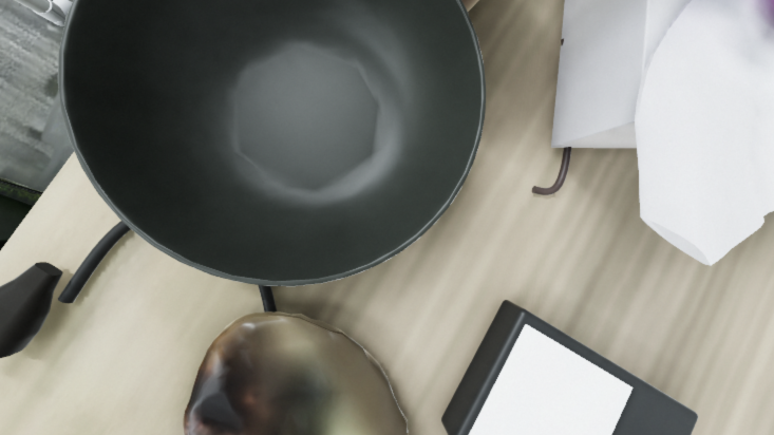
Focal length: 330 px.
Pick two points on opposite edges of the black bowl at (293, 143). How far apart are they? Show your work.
Actual span ≈ 17.4 cm
Edge pixels: (58, 83), (485, 83)
Span in the image = 485 − 58 = 427 px
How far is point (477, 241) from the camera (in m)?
0.210
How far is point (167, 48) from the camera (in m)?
0.162
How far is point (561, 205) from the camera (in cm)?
22.1
